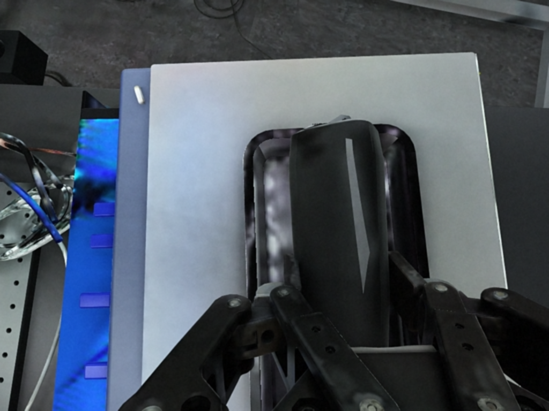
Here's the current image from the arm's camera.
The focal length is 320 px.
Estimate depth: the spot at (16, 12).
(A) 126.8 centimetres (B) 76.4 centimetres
A
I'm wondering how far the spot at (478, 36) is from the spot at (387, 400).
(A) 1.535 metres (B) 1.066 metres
A
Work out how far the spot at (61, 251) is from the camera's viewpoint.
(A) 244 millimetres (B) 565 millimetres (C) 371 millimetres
C
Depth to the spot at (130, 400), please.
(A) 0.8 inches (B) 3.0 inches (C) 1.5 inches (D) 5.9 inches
B
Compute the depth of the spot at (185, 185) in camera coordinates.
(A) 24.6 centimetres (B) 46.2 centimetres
A
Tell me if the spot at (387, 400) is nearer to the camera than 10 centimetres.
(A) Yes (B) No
A
